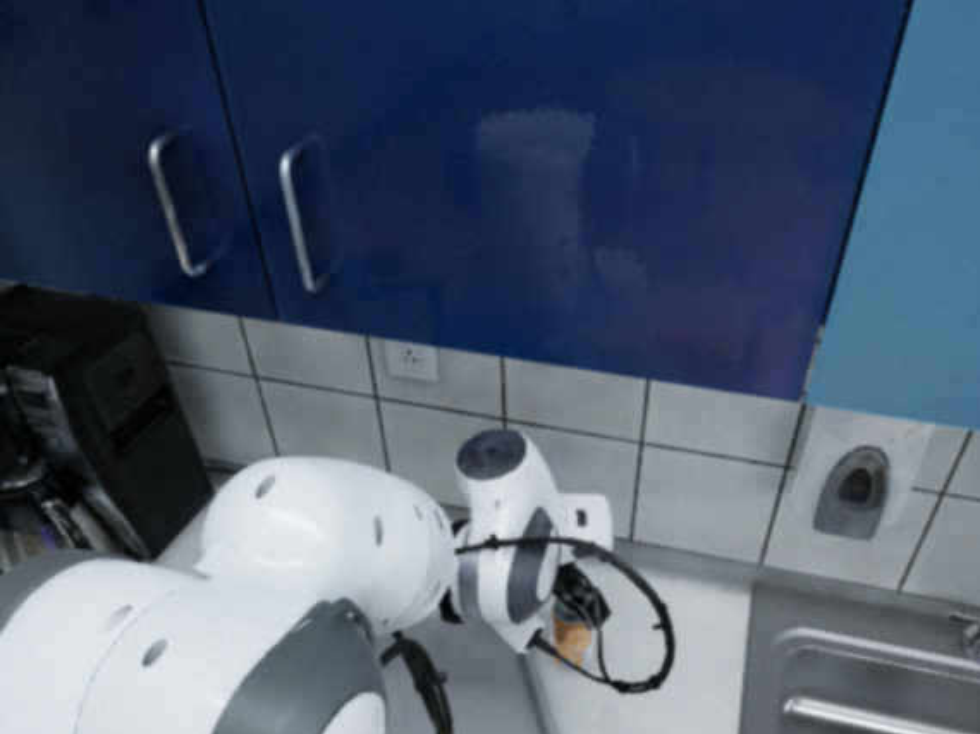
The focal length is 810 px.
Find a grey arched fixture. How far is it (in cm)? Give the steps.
Pixel: (846, 492)
Opposite edges: (823, 483), (886, 498)
Span in pixels = √((886 − 823)² + (498 − 483)²) = 65 px
Physical span ≈ 7.5 cm
Distance from the camera = focal length × physical span ÷ span in pixels = 810 × 7.5 ÷ 65 = 93.5 cm
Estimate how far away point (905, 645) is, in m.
1.138
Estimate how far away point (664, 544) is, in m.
1.271
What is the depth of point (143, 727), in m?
0.342
